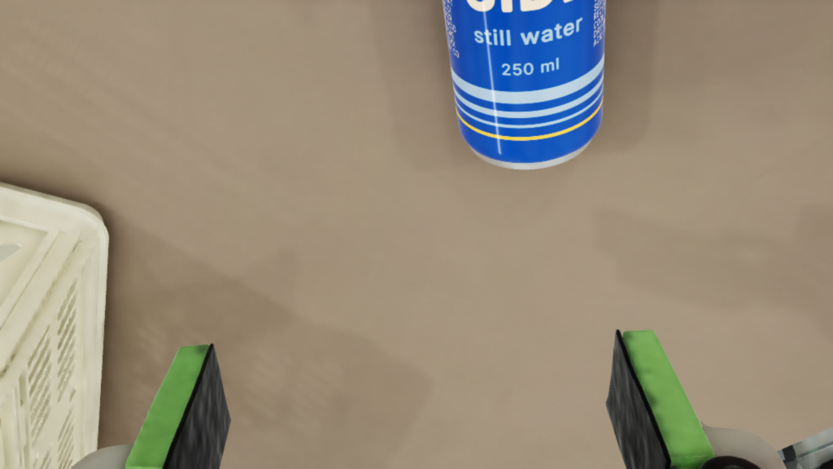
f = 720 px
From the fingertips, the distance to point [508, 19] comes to 10.6 centimeters.
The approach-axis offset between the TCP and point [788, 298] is 16.7 centimeters.
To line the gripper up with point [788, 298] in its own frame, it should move 19.0 centimeters right and 9.8 centimeters down.
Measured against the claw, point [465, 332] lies right.
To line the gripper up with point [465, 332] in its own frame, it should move 2.9 centimeters right and 13.1 centimeters down.
